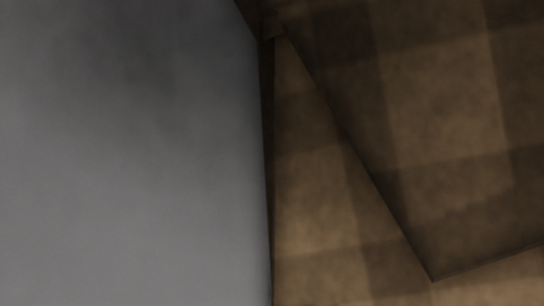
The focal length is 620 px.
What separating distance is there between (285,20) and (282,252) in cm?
5.8

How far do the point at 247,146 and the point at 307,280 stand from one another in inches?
1.56

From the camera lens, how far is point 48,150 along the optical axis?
187mm

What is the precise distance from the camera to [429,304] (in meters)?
0.149

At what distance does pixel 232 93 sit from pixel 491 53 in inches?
2.68

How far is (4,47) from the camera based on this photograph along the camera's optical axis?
0.190m

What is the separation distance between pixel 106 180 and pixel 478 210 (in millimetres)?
104

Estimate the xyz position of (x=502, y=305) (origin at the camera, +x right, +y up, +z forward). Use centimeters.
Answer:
(5.4, -3.6, 14.6)

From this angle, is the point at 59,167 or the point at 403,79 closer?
the point at 403,79

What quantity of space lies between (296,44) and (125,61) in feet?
0.183

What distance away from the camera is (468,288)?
14.6cm

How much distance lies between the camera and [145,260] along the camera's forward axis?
17.9cm

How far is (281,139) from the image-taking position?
157mm

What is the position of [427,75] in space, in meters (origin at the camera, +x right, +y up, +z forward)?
(0.036, 0.018, 0.143)

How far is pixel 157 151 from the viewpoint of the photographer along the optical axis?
0.581 ft

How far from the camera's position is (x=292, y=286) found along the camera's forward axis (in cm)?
15.8

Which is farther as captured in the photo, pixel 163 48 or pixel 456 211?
pixel 163 48

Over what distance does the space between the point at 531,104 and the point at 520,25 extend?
1.7 cm

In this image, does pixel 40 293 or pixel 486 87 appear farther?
pixel 40 293

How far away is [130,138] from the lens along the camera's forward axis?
7.06 inches

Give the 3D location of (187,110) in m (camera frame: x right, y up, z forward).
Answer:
(-0.024, 0.012, 0.174)
